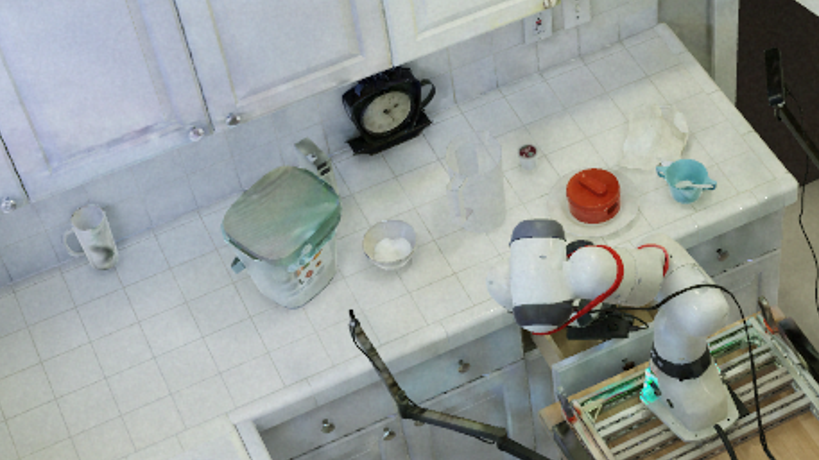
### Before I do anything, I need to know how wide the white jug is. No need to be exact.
0.1 m

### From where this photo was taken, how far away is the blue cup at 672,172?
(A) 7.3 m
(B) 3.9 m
B

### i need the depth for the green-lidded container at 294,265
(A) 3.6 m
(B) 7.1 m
A

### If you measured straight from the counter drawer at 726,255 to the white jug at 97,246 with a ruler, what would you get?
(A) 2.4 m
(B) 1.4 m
B

